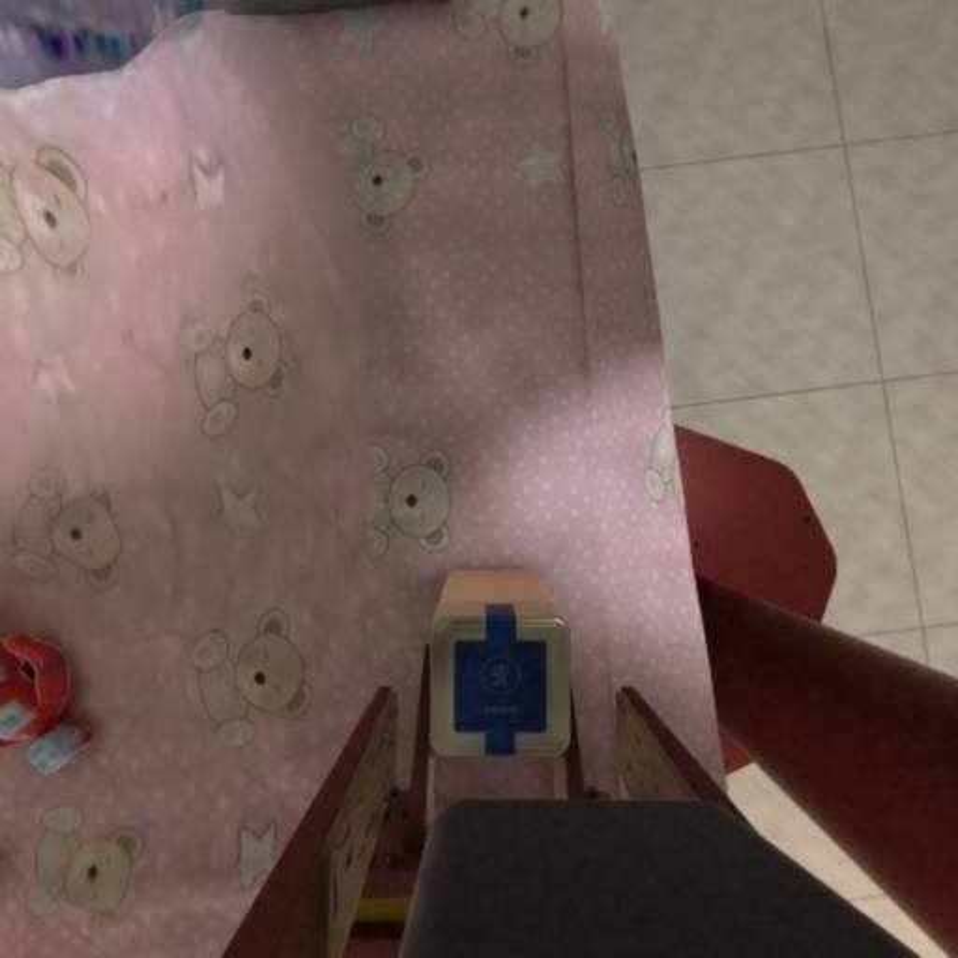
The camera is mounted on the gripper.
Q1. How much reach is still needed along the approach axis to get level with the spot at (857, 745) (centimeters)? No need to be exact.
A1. That'd be 8 centimeters.

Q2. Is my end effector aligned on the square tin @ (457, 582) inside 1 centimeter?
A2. No

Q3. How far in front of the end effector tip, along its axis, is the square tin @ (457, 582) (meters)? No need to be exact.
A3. Roughly 0.05 meters.

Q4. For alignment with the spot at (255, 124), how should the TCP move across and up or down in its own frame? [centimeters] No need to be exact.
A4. Move 13 centimeters to the left and 26 centimeters up.

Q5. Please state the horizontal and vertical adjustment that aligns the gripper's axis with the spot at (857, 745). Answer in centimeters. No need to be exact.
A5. The alignment correction needed for the spot at (857, 745) in the gripper's own frame is 20 centimeters to the right and 7 centimeters down.

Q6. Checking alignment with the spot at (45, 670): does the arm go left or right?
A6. My answer: left.

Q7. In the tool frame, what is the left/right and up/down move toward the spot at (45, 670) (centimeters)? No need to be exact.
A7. In the tool frame, pointing the fingers straight at the spot at (45, 670) calls for a shift of 23 centimeters to the left and 2 centimeters down.

